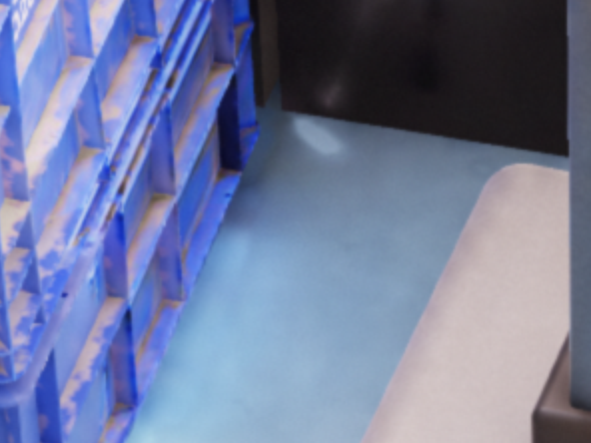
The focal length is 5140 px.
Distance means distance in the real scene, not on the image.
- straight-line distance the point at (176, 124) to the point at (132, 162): 19 cm
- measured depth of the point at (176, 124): 445 cm
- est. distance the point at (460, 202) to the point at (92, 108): 59 cm
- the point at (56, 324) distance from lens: 412 cm
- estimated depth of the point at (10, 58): 391 cm
